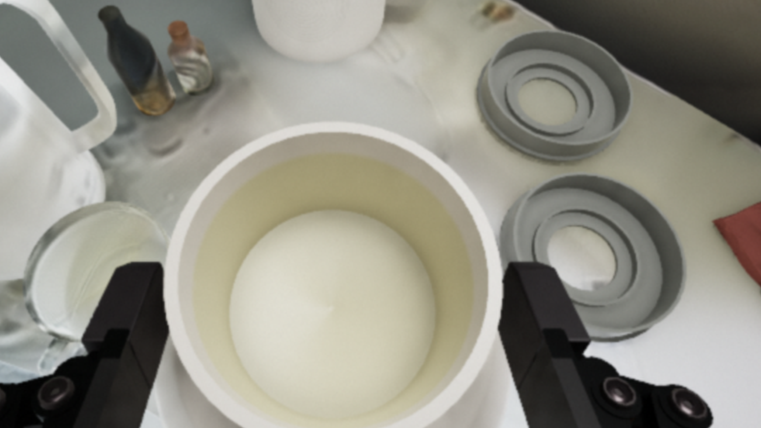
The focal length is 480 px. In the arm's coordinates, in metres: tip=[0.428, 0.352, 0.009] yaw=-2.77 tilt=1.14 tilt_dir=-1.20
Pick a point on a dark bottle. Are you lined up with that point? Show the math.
Dark bottle: at (154, 80)
Going straight down, the gripper lands at: (333, 308)
Error right in the picture: about -0.148 m
Error up in the picture: about 0.231 m
Picture right, in the arm's axes = (cos(yaw), sin(yaw)) = (cos(-2.77), sin(-2.77)) = (-0.932, -0.363)
Picture up, in the arm's axes = (-sin(yaw), cos(yaw)) = (0.363, -0.932)
Move = error right * picture right + error up * picture up = -0.148 * (-0.932, -0.363) + 0.231 * (0.363, -0.932) = (0.222, -0.162) m
Goal = tip + move = (0.428, 0.352) + (0.222, -0.162) = (0.650, 0.190) m
Length of the move = sqrt(0.222^2 + (-0.162)^2) = 0.275 m
Lined up (within 0.02 m)? 0.275 >= 0.02, so no
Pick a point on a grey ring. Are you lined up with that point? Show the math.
Grey ring: at (635, 310)
Going straight down, the gripper lands at: (333, 308)
Error right in the picture: about 0.228 m
Error up in the picture: about 0.046 m
Picture right, in the arm's axes = (cos(yaw), sin(yaw)) = (cos(-2.77), sin(-2.77)) = (-0.932, -0.363)
Picture up, in the arm's axes = (-sin(yaw), cos(yaw)) = (0.363, -0.932)
Move = error right * picture right + error up * picture up = 0.228 * (-0.932, -0.363) + 0.046 * (0.363, -0.932) = (-0.196, -0.126) m
Goal = tip + move = (0.428, 0.352) + (-0.196, -0.126) = (0.232, 0.226) m
Length of the move = sqrt((-0.196)^2 + (-0.126)^2) = 0.233 m
Lined up (within 0.02 m)? 0.233 >= 0.02, so no
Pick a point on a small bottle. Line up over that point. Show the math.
Small bottle: at (194, 54)
Going straight down, the gripper lands at: (333, 308)
Error right in the picture: about -0.115 m
Error up in the picture: about 0.253 m
Picture right, in the arm's axes = (cos(yaw), sin(yaw)) = (cos(-2.77), sin(-2.77)) = (-0.932, -0.363)
Picture up, in the arm's axes = (-sin(yaw), cos(yaw)) = (0.363, -0.932)
Move = error right * picture right + error up * picture up = -0.115 * (-0.932, -0.363) + 0.253 * (0.363, -0.932) = (0.199, -0.194) m
Goal = tip + move = (0.428, 0.352) + (0.199, -0.194) = (0.627, 0.158) m
Length of the move = sqrt(0.199^2 + (-0.194)^2) = 0.278 m
Lined up to begin with (within 0.02 m)? 0.278 >= 0.02, so no
